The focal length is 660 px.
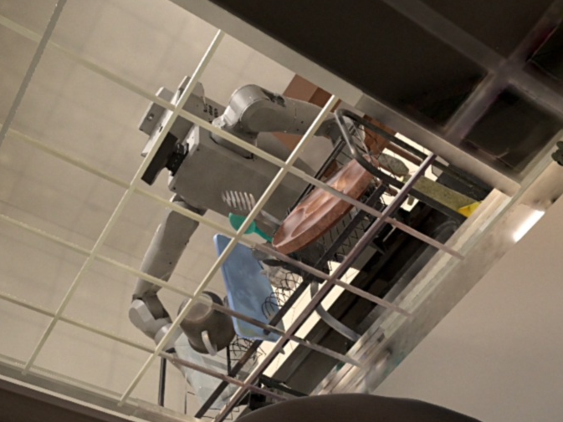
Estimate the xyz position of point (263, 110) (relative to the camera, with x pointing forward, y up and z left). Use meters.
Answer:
(1.953, 0.299, 0.055)

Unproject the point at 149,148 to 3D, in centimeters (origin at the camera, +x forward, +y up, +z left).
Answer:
(209.2, 20.1, 42.3)

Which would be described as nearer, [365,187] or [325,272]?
[365,187]

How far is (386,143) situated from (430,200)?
201.6 cm

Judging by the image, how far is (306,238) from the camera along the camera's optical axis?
52.27 inches

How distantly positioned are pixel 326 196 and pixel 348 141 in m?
0.179

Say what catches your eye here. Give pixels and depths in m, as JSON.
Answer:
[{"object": "dish rack", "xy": [375, 197], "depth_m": 1.313}]

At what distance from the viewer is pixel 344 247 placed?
2231 millimetres

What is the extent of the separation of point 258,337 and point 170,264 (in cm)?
83.2

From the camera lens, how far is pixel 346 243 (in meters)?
2.223

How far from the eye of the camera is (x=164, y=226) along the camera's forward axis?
2.148m

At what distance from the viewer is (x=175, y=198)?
2.124m

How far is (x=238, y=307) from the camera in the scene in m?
1.471

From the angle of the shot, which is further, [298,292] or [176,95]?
[176,95]

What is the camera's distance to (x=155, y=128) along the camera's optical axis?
2100 millimetres

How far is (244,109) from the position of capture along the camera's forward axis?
6.360 ft

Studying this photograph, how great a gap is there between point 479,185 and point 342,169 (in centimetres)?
37.3

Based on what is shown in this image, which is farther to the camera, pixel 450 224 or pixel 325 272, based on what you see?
pixel 450 224
